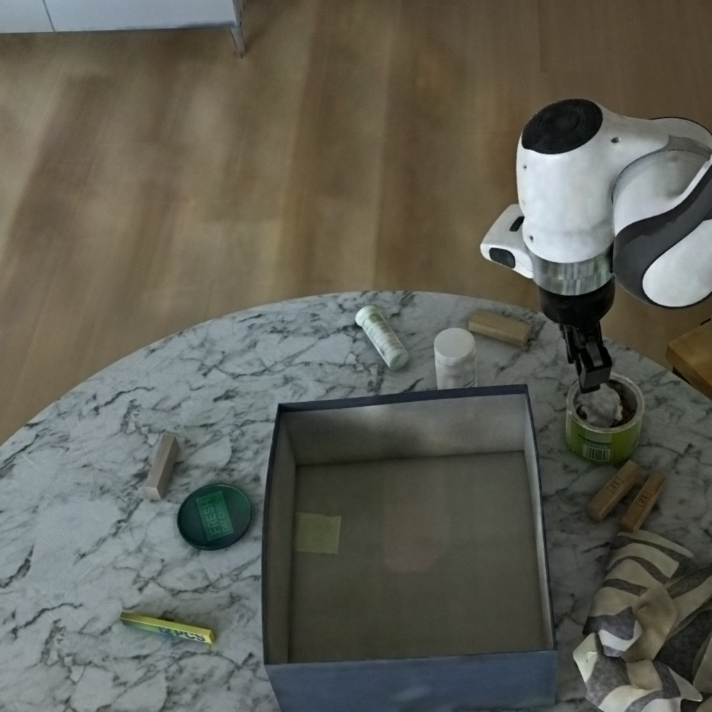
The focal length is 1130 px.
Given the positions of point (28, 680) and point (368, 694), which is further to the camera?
point (28, 680)

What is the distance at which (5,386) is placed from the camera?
95.82 inches

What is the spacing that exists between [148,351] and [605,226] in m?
0.66

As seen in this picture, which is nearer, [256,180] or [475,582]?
[475,582]

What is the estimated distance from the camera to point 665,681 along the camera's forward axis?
3.349 ft

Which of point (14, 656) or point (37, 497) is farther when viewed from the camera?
point (37, 497)

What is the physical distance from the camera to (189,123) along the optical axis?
2964mm

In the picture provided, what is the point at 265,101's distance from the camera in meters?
2.99

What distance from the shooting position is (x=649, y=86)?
2.86 meters

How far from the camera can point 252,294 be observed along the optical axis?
8.316ft

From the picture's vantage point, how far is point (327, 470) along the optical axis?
1.29 meters

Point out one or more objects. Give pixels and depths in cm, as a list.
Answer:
- white tube [365, 319]: 140.0 cm
- green round lid [211, 514]: 126.6 cm
- small yellow-green box [156, 624]: 117.1 cm
- wooden block [505, 334]: 137.8 cm
- open box [439, 590]: 117.7 cm

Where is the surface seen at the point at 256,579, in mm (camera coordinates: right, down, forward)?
(-107, 239, 1212)

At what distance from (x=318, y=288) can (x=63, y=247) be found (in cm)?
64.8

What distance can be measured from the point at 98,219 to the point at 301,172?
1.666ft

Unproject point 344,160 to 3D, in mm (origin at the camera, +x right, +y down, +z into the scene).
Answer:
(-28, -484, 2801)

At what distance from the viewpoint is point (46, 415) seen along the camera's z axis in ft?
4.57

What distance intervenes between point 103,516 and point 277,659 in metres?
0.31
